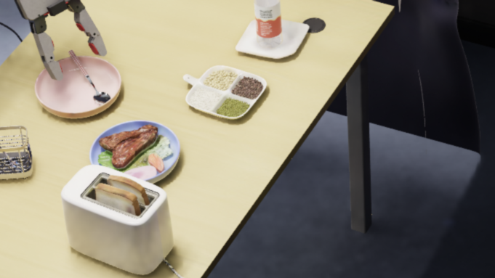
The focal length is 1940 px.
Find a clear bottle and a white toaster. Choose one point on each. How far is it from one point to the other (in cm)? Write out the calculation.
Clear bottle: at (270, 18), depth ~ 465.7 cm
White toaster: at (110, 228), depth ~ 413.9 cm
Gap across the image ~ 61.2 cm
Depth gap = 465.7 - 413.9 = 51.8 cm
Total distance = sqrt(gap across the image**2 + depth gap**2) = sqrt(61.2**2 + 51.8**2) = 80.2 cm
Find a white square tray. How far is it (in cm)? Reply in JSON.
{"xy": [248, 42], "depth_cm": 474.0}
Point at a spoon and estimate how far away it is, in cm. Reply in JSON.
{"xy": [103, 98], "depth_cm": 463.7}
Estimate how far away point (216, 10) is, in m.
4.854
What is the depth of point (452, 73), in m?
5.265
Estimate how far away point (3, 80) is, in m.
4.721
